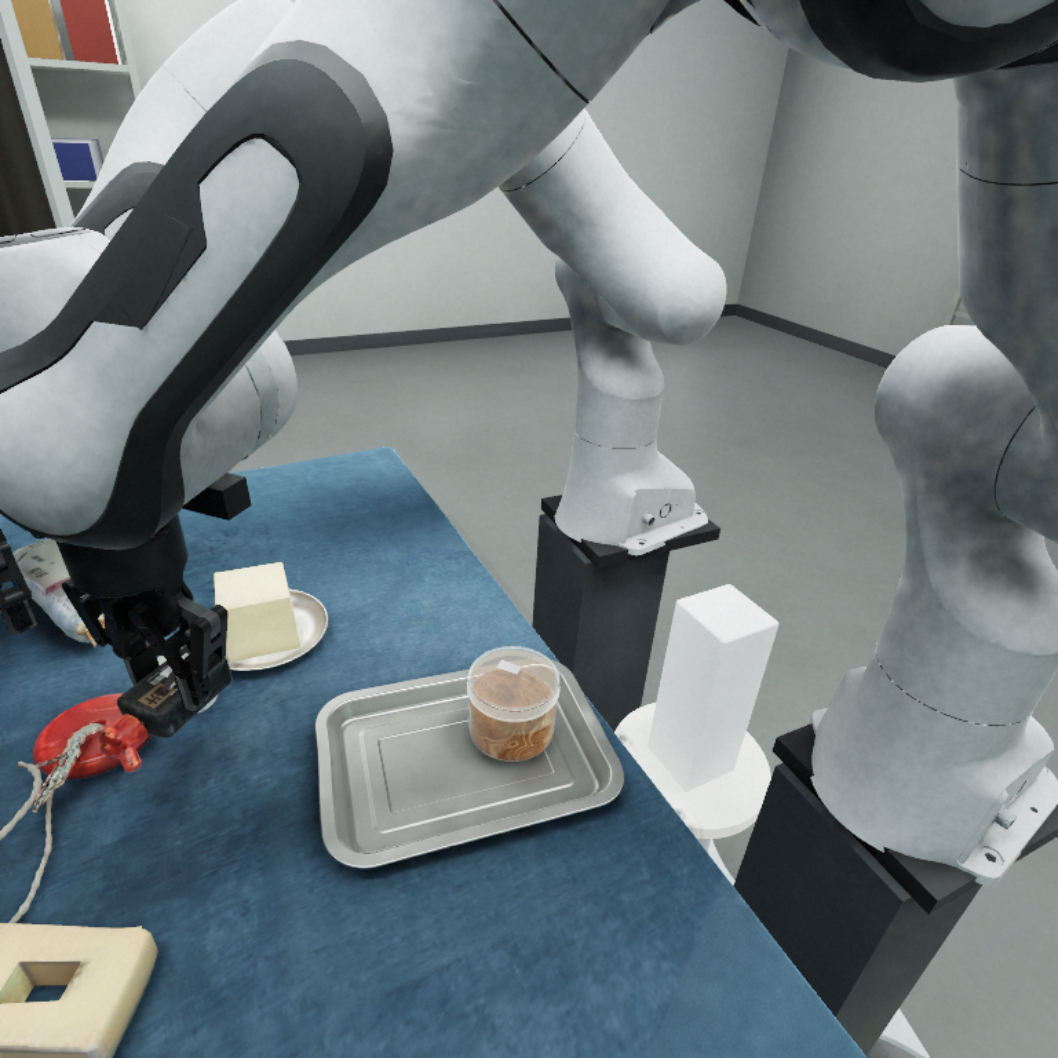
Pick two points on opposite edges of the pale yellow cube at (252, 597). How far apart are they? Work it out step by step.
Real size ~ 9.7 cm
Edge pixels: (246, 567), (264, 655)
Size in the image = sqrt((264 - 246)**2 + (655 - 567)**2) = 90 px
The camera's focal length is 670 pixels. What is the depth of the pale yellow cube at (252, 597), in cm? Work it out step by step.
Depth = focal length * real size / size in the image = 670 * 9.7 / 90 = 72.2 cm
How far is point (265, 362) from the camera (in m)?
0.39
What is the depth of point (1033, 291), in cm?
32.3
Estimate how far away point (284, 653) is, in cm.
72.2
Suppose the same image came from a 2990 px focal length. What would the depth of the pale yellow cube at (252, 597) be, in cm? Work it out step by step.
Depth = focal length * real size / size in the image = 2990 * 9.7 / 90 = 322.3 cm
